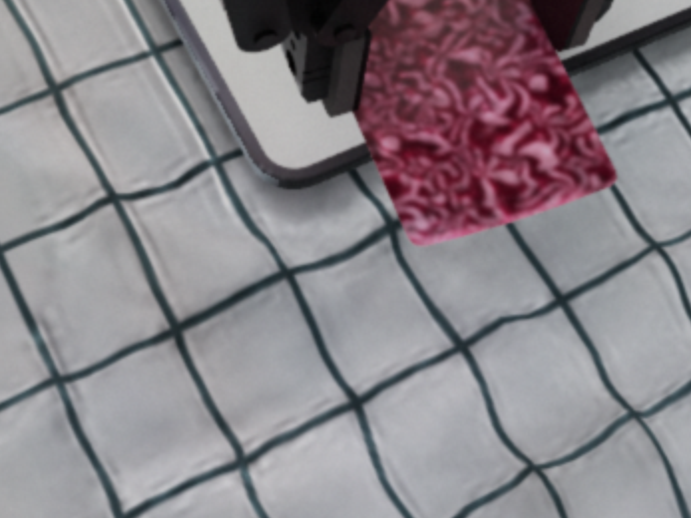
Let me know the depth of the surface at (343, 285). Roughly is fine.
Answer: ~48 centimetres
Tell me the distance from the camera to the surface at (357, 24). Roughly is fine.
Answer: ~32 centimetres
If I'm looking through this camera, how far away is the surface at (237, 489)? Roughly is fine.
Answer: ~45 centimetres
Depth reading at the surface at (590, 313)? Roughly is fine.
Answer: ~48 centimetres
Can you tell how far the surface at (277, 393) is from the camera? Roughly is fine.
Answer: ~47 centimetres
